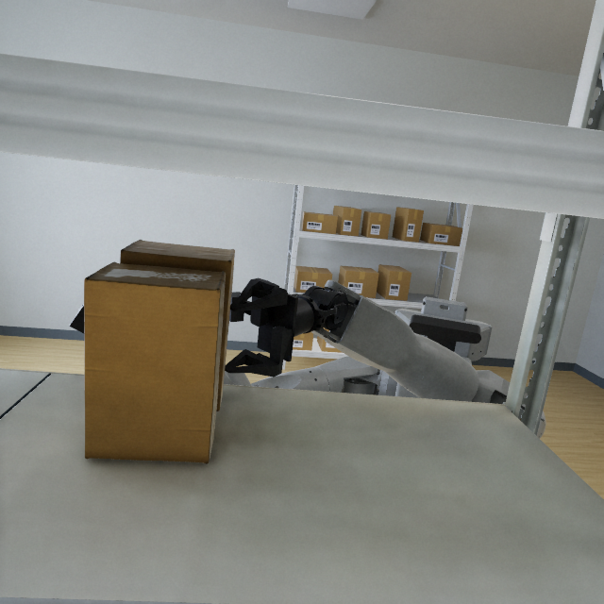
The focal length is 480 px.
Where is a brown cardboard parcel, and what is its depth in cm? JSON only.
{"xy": [162, 416], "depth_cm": 50.4}
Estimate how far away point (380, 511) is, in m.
0.48
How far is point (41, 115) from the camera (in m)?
0.26
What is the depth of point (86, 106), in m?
0.26
